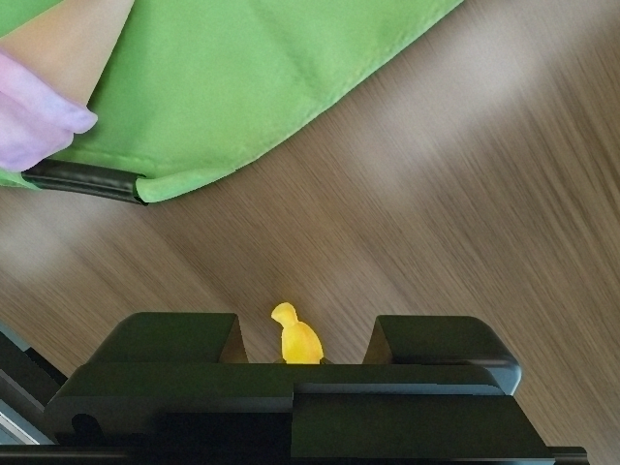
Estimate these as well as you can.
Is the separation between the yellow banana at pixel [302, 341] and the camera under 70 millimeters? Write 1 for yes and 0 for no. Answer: 0
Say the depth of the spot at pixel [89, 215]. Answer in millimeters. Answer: Approximately 145 millimeters
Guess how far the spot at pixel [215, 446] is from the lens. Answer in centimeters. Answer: Approximately 3.8 centimeters
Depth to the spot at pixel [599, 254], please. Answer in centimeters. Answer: Approximately 14.7 centimeters
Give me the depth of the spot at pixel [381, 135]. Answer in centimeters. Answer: Approximately 13.3 centimeters
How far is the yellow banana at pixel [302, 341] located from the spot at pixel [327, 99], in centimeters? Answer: Approximately 10.9 centimeters
